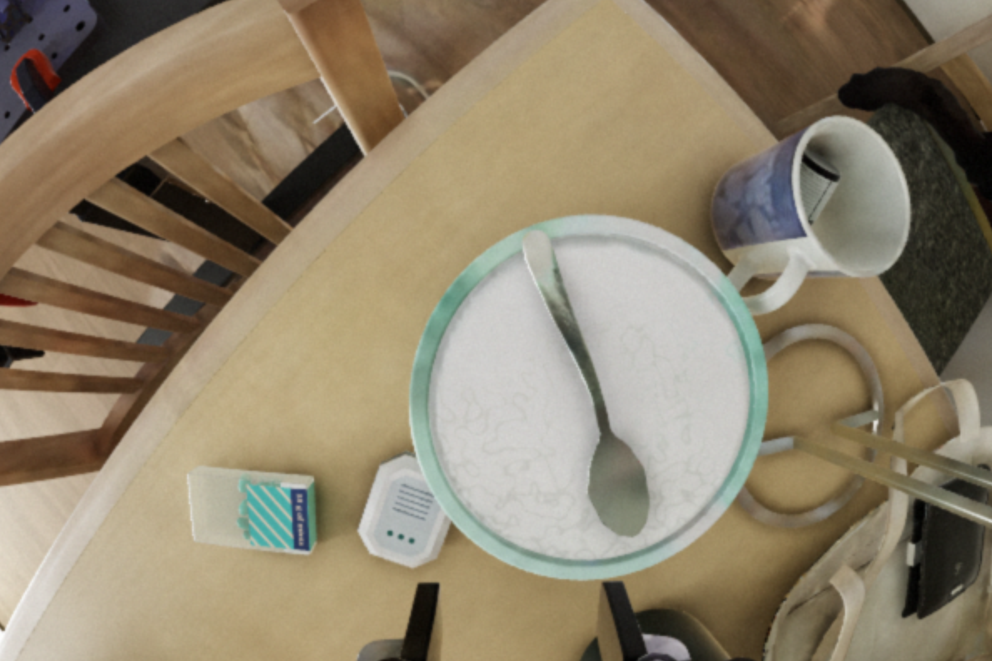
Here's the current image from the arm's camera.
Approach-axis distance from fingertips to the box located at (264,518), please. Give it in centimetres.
10.8 cm
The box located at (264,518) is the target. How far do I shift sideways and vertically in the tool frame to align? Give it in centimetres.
left 13.4 cm / down 3.3 cm
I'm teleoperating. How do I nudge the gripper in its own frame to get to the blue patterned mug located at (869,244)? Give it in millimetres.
right 187 mm / up 118 mm / forward 102 mm
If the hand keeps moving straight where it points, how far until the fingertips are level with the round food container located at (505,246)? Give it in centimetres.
8.1 cm
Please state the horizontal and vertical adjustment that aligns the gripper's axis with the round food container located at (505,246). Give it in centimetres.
left 0.4 cm / up 10.9 cm
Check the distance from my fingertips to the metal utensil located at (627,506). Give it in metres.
0.085 m
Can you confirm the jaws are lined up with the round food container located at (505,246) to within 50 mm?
nope
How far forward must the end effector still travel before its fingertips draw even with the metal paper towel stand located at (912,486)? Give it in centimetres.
4.1 cm
